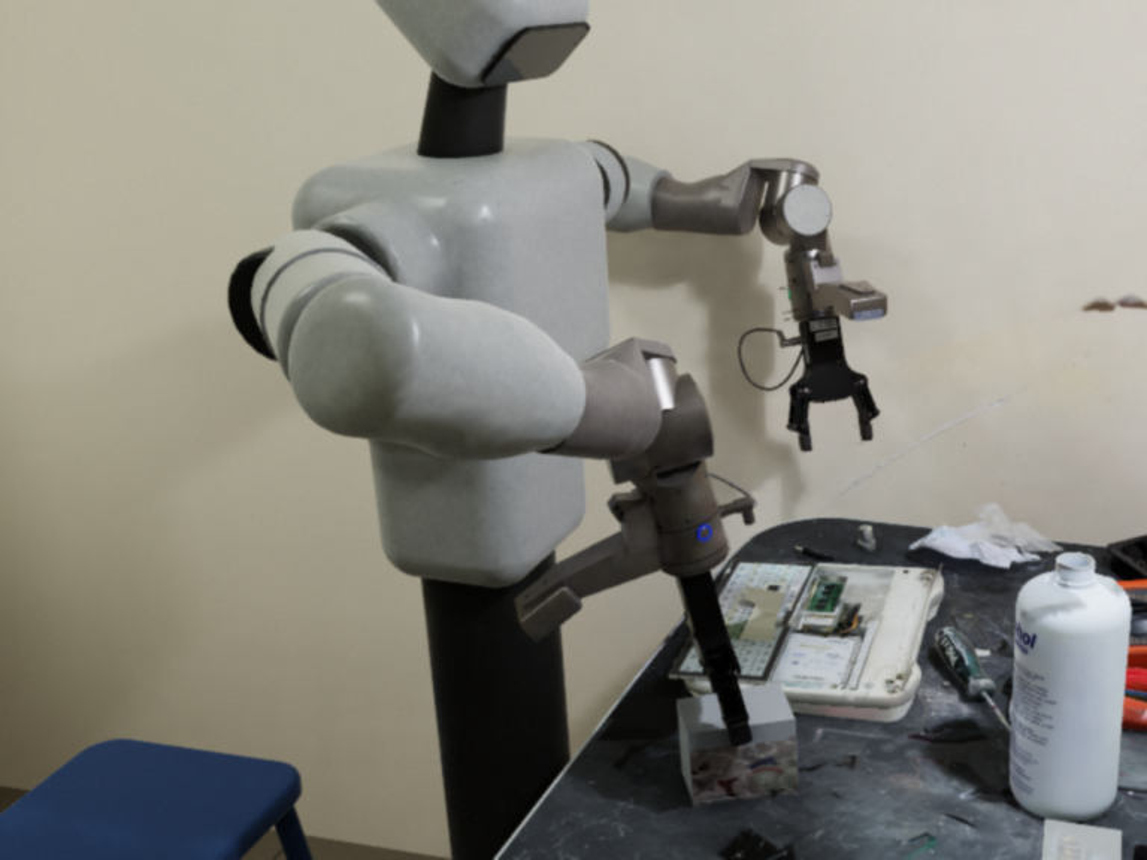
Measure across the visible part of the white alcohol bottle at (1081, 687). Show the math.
True size ≈ 8.7 cm
Edges: (1012, 684), (1124, 689)
Size in pixels = √((1124 − 1012)² + (689 − 684)²) = 112 px
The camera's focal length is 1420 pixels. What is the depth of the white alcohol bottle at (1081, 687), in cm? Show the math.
Distance = focal length × true size ÷ size in pixels = 1420 × 8.7 ÷ 112 = 110.3 cm
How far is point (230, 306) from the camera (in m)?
1.02
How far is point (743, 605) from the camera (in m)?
1.45
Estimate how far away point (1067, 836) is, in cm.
111.2
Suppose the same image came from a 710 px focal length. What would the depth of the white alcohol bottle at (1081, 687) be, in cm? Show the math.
Distance = focal length × true size ÷ size in pixels = 710 × 8.7 ÷ 112 = 55.2 cm
